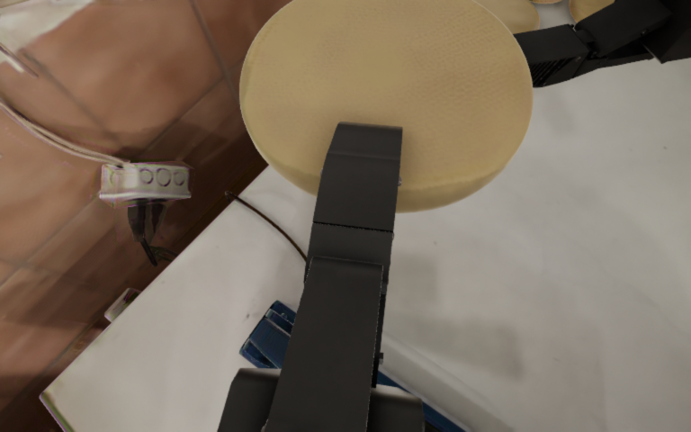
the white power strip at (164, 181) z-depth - 50.6cm
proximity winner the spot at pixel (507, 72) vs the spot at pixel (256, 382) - the spot at pixel (256, 382)
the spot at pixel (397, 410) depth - 9.2cm
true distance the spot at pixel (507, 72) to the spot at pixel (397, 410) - 15.9cm
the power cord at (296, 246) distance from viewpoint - 43.6cm
